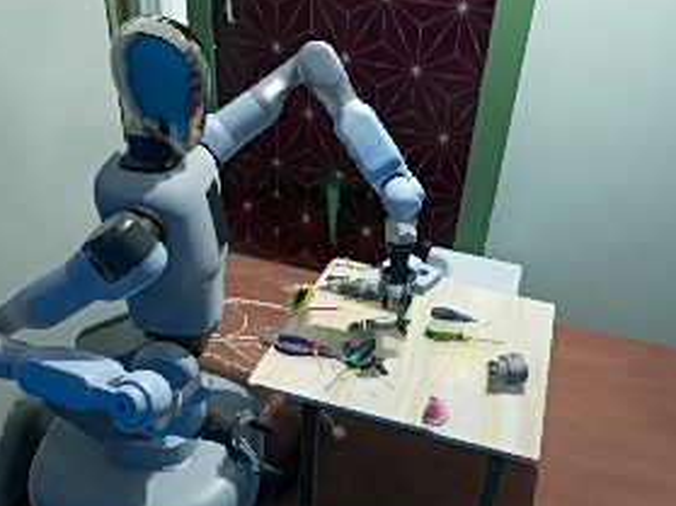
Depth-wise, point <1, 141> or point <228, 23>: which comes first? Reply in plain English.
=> Point <1, 141>.
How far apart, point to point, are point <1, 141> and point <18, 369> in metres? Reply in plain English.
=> I'd say 0.65 meters.
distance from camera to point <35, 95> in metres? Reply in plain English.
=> Estimated at 1.68 meters.
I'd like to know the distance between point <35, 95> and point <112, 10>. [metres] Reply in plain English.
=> About 0.37 meters, straight-line.
